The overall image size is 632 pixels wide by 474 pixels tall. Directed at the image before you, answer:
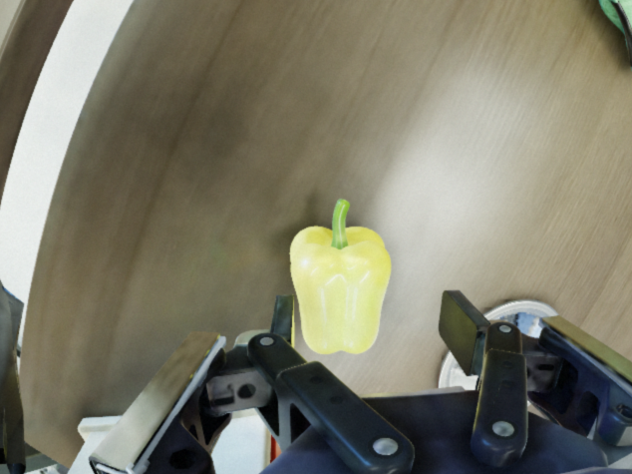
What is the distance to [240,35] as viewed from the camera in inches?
6.61

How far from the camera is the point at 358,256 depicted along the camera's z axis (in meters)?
0.156

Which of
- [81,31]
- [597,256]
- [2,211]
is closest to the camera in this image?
[597,256]

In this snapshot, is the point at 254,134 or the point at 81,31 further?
the point at 81,31

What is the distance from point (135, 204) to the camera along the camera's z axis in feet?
0.611

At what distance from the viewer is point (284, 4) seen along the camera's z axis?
165 millimetres

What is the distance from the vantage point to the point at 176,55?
0.552 ft

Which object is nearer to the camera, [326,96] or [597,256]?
[326,96]

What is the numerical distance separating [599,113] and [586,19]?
6.0 cm

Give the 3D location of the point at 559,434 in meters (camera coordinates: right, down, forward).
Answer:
(0.057, 0.046, 0.069)

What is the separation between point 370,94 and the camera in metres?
0.179

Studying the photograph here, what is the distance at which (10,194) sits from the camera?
84.0 cm

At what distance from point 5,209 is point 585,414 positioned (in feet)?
4.066

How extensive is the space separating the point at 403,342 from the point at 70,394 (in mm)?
228

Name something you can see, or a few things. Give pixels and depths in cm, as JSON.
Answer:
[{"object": "yellow bell pepper", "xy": [353, 268], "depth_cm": 15.5}]

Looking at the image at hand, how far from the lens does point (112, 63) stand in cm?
16.6

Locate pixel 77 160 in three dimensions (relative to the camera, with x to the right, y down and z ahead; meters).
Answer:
(-0.129, -0.042, 0.178)

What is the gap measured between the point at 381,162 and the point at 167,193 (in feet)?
0.358
